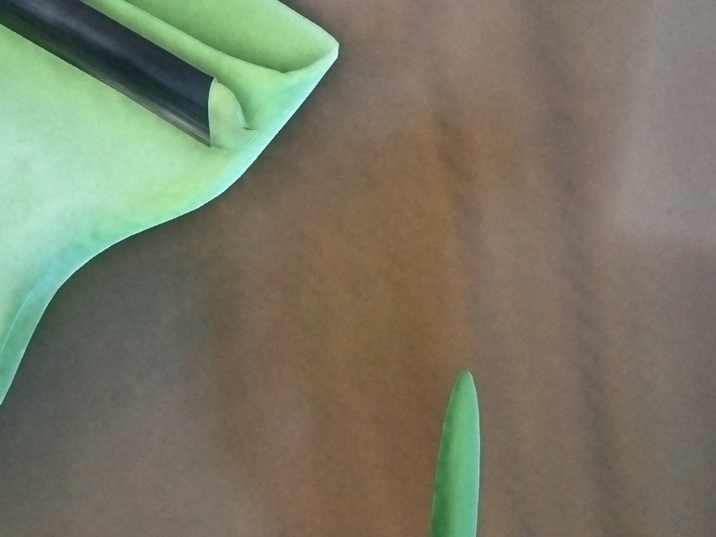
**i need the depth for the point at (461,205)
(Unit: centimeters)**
Looks like 14.4 centimeters.

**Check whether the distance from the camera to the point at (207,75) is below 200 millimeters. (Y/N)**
Y

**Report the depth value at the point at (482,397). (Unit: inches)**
6.2 inches, roughly.

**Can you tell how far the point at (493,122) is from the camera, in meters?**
The camera is 0.140 meters from the point at (493,122).

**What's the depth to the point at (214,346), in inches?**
Maybe 5.9 inches.

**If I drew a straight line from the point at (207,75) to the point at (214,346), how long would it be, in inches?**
Roughly 2.4 inches in a straight line.

